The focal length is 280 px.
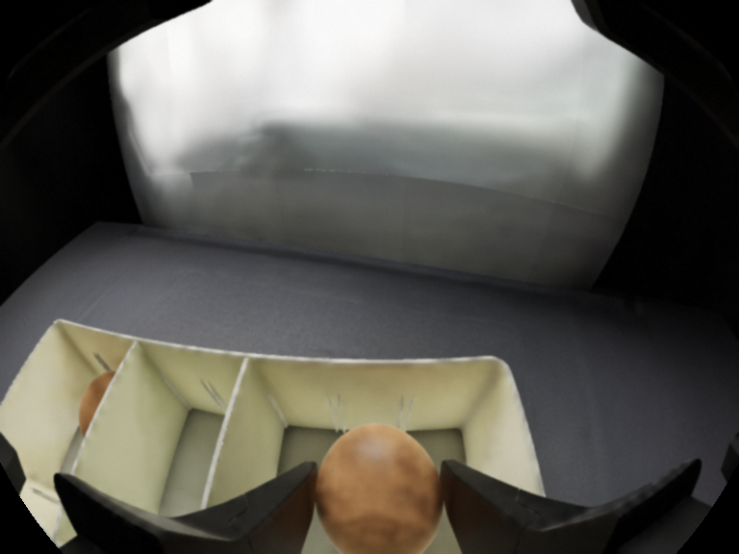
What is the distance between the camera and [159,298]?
239 millimetres

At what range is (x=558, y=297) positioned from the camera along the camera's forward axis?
0.239 m

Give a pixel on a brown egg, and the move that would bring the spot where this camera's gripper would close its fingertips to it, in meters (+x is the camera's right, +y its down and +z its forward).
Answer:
(377,486), offset (0.000, -0.013, -0.020)

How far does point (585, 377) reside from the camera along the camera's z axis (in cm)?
16.5

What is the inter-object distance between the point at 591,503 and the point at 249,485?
18.6 cm

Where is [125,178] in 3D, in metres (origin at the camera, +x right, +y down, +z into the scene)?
(-0.669, -0.271, 0.545)

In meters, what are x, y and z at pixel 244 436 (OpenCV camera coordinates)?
(-0.051, 0.065, 0.095)

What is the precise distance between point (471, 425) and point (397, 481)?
86 mm

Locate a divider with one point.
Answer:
[139,402]

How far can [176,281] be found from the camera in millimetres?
263

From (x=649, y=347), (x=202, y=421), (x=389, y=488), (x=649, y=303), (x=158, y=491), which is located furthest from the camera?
(x=649, y=303)

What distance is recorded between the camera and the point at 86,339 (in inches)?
4.70

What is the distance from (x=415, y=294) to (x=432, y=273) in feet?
0.123

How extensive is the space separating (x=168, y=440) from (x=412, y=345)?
178 mm

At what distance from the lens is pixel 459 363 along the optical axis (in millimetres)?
107

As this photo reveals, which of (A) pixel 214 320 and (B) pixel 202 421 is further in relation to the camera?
(A) pixel 214 320

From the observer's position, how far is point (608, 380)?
6.24 inches

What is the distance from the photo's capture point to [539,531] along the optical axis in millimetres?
30

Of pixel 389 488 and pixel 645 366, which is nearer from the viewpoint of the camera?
pixel 389 488
